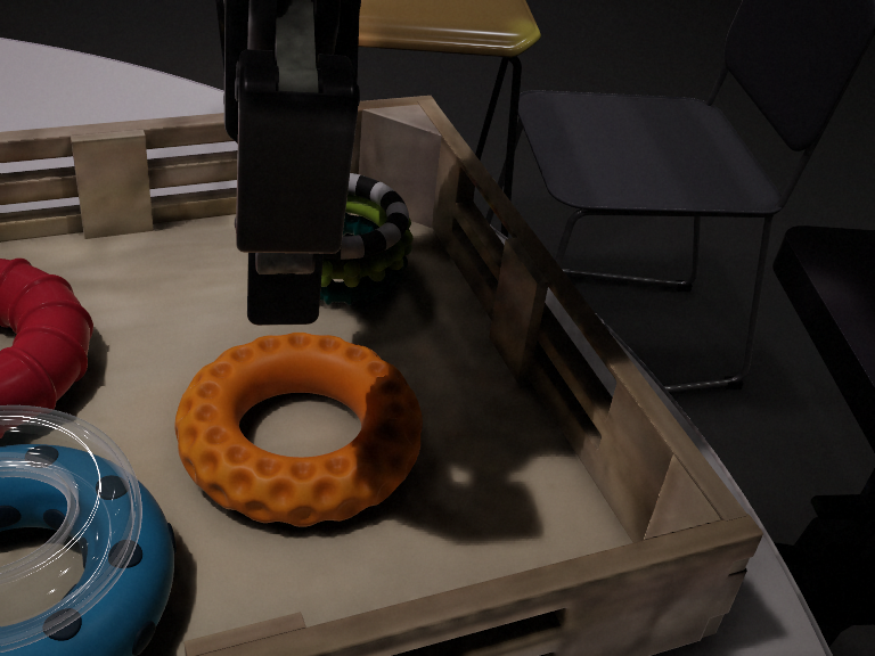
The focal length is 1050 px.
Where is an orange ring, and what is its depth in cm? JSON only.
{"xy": [199, 436], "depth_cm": 35.7}
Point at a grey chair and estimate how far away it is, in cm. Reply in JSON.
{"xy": [681, 179], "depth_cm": 186.7}
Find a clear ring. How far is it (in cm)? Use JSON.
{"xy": [91, 458], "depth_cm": 30.7}
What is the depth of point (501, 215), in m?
0.428
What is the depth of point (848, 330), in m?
0.518
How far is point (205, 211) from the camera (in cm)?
49.3
